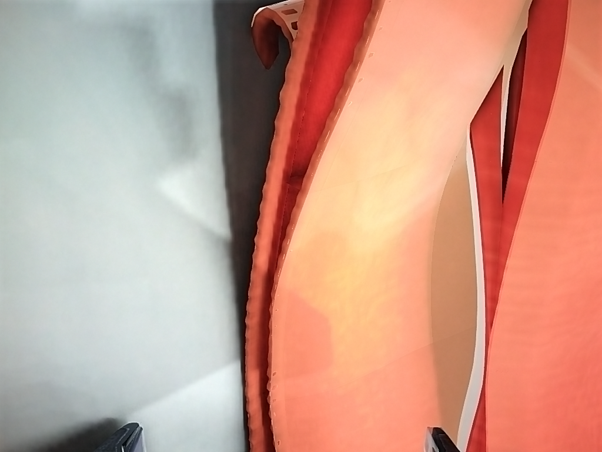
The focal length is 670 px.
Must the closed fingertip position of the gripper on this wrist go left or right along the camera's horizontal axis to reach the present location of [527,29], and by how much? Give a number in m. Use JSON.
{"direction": "right", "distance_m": 0.037}

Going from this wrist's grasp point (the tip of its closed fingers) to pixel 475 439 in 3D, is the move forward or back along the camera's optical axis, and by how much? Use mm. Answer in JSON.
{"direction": "forward", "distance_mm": 28}

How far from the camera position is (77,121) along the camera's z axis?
0.299 ft

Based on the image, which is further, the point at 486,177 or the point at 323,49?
the point at 486,177

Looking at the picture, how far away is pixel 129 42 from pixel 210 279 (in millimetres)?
40

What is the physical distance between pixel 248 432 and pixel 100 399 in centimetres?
3.2

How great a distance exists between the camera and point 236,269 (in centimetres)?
11.4

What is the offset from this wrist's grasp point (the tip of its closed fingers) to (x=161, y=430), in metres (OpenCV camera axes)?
(-0.022, -0.001, 0.010)

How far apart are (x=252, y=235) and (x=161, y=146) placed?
23 mm

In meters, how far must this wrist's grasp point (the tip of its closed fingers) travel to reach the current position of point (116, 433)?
0.026

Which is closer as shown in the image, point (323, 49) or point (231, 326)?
point (323, 49)

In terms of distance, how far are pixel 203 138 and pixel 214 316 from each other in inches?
1.23

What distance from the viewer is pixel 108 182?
0.316 ft

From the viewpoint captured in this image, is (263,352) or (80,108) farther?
(263,352)

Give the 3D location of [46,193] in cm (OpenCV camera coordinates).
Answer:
(-3.5, -0.4, 9.2)

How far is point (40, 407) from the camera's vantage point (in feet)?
0.331

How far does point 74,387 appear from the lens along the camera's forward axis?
10.3cm

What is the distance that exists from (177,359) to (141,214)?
27mm

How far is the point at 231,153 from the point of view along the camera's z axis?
4.19 inches

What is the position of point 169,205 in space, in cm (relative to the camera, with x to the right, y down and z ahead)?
(-2.0, -0.3, 10.3)

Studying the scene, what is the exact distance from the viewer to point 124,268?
102 millimetres

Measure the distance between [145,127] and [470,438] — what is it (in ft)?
0.294

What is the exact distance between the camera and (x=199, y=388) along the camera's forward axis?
117 mm

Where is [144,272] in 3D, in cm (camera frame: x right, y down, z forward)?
(-2.4, 0.7, 10.4)

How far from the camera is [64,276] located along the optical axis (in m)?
0.097
